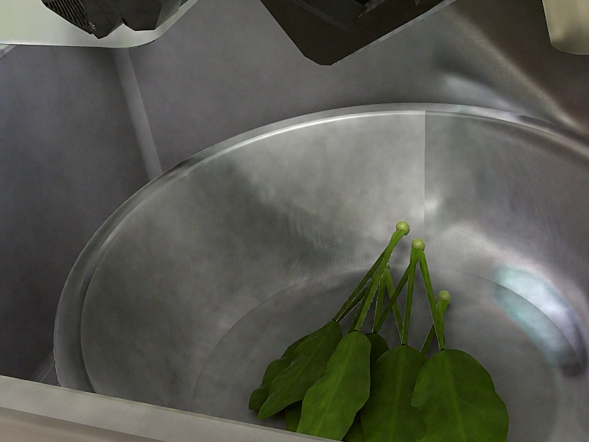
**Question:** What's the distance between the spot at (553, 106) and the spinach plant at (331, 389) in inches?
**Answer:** 10.4

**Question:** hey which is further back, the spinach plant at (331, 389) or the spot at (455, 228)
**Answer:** spot at (455, 228)

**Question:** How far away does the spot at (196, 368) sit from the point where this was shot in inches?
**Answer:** 24.6

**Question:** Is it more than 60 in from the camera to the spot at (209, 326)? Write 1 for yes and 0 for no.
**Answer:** 0

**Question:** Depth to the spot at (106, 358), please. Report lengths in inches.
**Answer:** 20.7

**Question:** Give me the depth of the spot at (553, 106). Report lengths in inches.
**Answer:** 24.8

